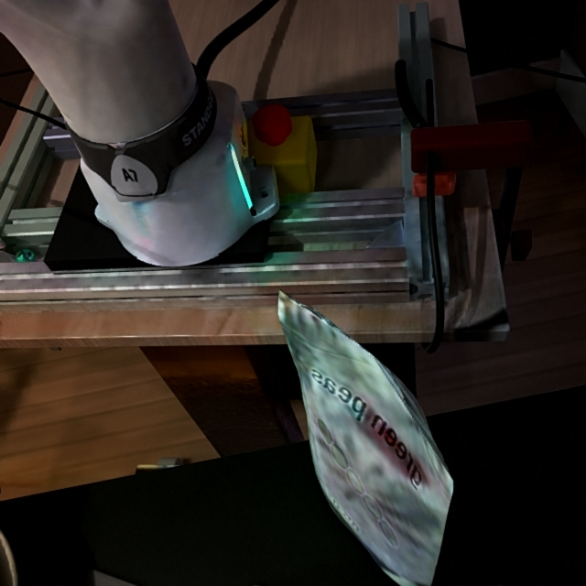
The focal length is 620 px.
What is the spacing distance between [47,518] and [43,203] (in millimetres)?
382

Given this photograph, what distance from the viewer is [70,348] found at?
60.37 inches

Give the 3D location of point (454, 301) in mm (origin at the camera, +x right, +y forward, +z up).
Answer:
(148, 568, -8)

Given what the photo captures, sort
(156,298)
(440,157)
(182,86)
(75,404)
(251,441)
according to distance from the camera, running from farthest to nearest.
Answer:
(75,404) > (251,441) > (156,298) > (440,157) > (182,86)

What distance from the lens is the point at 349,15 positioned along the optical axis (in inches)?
33.43

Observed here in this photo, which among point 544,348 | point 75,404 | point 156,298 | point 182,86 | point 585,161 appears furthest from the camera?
point 585,161

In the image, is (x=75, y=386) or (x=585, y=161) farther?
(x=585, y=161)

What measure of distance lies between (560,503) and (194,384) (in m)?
0.45

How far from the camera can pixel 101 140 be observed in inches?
18.57

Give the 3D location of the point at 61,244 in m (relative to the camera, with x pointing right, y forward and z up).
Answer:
(-0.229, 0.615, 0.049)

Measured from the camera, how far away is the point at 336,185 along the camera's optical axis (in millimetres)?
674

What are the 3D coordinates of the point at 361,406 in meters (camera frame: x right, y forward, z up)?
(0.040, 0.365, -0.066)

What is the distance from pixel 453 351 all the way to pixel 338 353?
1066 mm

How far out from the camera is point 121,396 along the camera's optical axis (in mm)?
1432

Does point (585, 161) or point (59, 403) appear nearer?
point (59, 403)

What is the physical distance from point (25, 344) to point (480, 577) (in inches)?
18.75

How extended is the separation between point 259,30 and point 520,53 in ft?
3.56

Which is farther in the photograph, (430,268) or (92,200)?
(92,200)

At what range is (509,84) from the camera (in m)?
1.73

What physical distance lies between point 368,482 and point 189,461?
998 millimetres

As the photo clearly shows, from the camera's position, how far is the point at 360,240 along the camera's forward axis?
2.041 feet

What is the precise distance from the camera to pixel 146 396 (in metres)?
1.42

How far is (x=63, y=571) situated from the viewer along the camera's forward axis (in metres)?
0.47
